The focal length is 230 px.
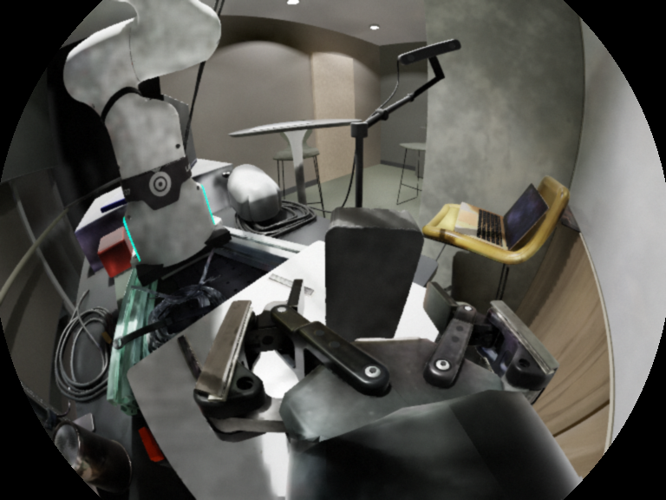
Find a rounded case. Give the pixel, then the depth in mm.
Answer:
(260, 198), 467 mm

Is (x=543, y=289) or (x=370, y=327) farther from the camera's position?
(x=543, y=289)

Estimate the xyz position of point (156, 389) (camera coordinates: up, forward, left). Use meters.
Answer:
(-0.123, 0.139, 0.156)

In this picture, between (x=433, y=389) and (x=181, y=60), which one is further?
(x=181, y=60)

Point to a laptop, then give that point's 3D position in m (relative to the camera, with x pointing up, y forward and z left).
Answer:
(522, 214), at (0.127, 0.645, -0.684)

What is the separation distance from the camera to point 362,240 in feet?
0.381

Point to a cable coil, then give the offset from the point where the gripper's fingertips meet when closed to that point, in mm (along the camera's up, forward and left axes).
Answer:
(81, 316), offset (-98, 72, 492)

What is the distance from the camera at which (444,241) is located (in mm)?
725

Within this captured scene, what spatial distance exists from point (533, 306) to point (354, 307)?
3.405 ft

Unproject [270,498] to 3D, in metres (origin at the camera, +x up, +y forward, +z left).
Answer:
(-0.162, 0.086, 0.041)

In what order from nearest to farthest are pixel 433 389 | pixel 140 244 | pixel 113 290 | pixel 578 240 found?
pixel 433 389, pixel 140 244, pixel 113 290, pixel 578 240

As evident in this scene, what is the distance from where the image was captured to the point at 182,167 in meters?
0.272

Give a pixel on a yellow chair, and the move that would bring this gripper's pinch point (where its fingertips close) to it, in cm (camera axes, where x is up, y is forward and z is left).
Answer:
[447, 217], offset (15.7, 69.2, -44.0)

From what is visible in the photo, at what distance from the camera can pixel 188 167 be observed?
11.48 inches

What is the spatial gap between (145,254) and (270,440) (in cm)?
31.5

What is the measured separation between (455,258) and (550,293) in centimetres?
65.6

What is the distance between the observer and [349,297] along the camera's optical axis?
5.52 inches

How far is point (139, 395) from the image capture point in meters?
0.129

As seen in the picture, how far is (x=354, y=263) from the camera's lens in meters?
0.125

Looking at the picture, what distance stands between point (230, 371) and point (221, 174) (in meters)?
0.628

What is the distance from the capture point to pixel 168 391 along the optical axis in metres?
0.141

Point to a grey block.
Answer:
(359, 287)
